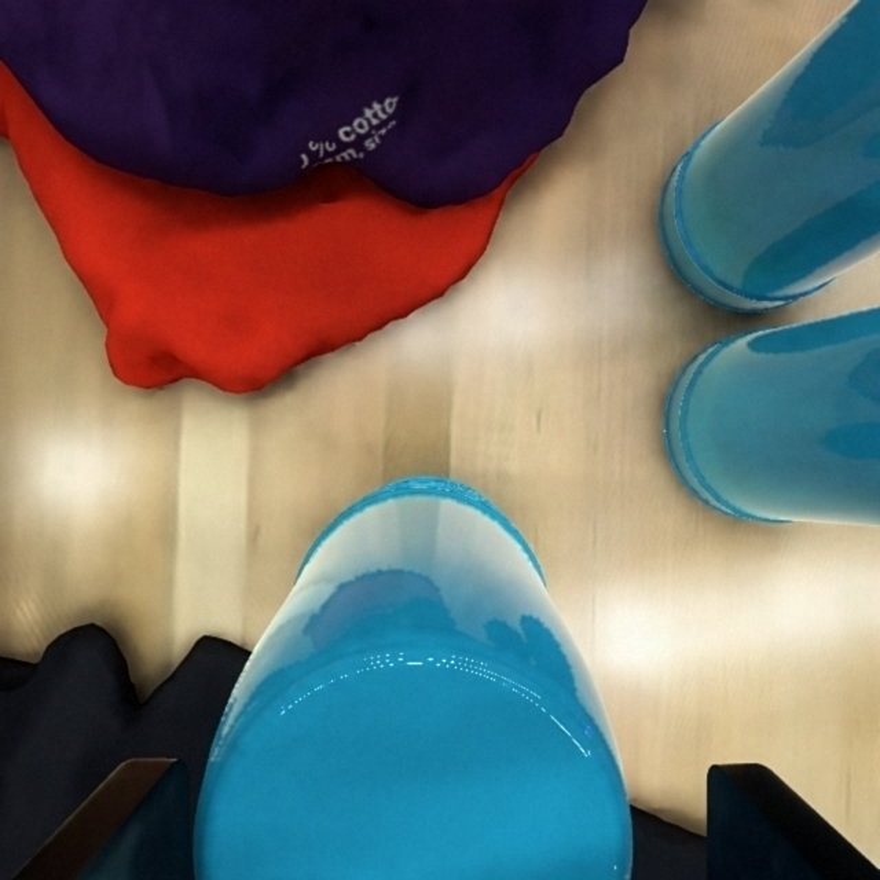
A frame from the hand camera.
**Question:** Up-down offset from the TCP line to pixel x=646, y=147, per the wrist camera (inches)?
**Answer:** up: 7 inches

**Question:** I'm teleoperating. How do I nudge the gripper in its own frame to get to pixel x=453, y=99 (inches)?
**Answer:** right: 0 inches, then up: 6 inches, then forward: 4 inches

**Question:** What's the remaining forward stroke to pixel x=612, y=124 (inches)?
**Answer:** approximately 6 inches

